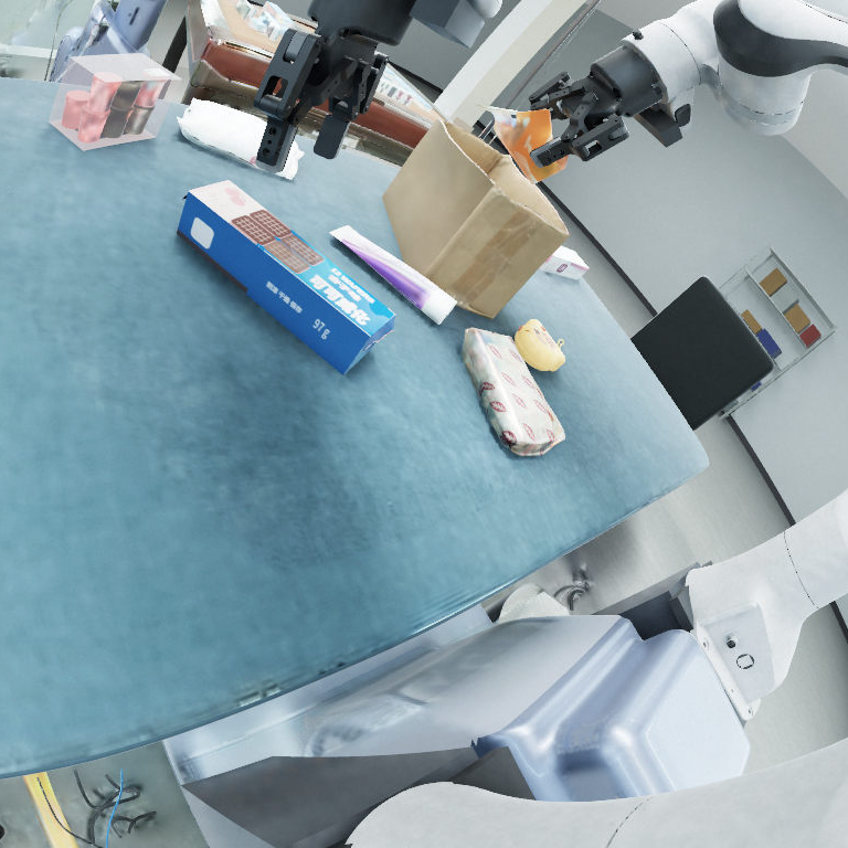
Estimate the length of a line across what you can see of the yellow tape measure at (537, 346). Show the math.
Real size ≈ 7.6 cm
Edge pixels: (518, 330), (561, 365)
Apparent size = sqrt((561 - 518)^2 + (365 - 330)^2) = 55 px
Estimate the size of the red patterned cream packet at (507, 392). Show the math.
Real size ≈ 15.6 cm
Edge pixels: (471, 327), (543, 454)
Apparent size = sqrt((543 - 471)^2 + (454 - 327)^2) = 146 px
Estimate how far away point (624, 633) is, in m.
0.489
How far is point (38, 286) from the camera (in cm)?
23.3
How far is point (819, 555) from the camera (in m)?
0.406
